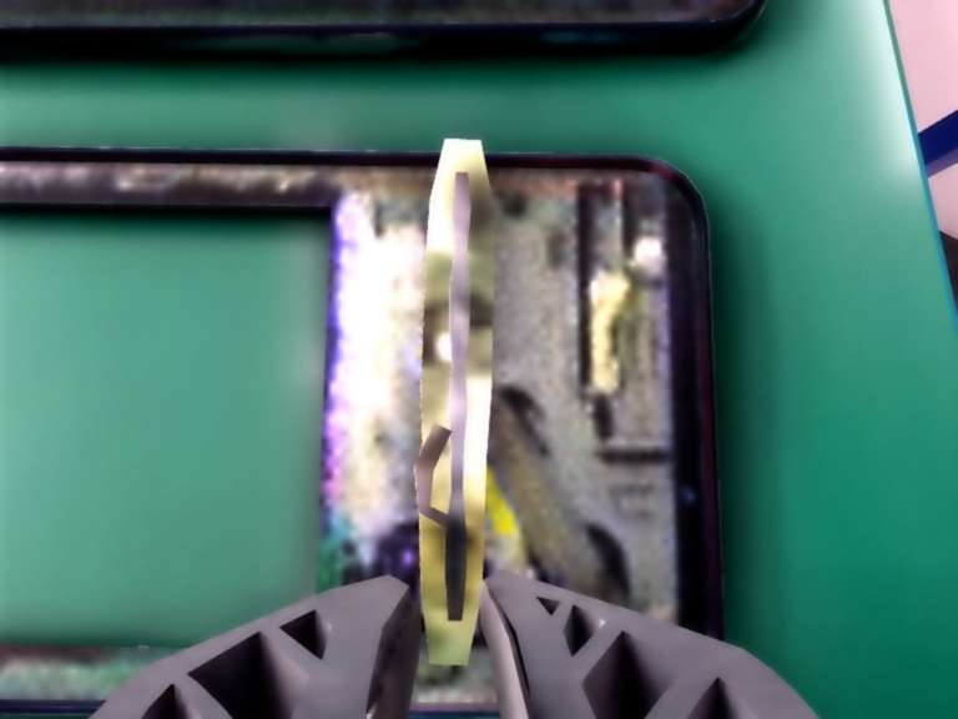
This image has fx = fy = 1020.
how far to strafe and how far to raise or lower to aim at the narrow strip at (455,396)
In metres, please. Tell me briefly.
That's 0.001m right and 0.025m up.

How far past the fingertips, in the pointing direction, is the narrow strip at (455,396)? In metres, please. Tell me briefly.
Looks like 0.007m.

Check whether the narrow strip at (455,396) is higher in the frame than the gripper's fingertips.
Yes.

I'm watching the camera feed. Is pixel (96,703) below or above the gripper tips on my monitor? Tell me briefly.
In the image, pixel (96,703) is below the gripper tips.

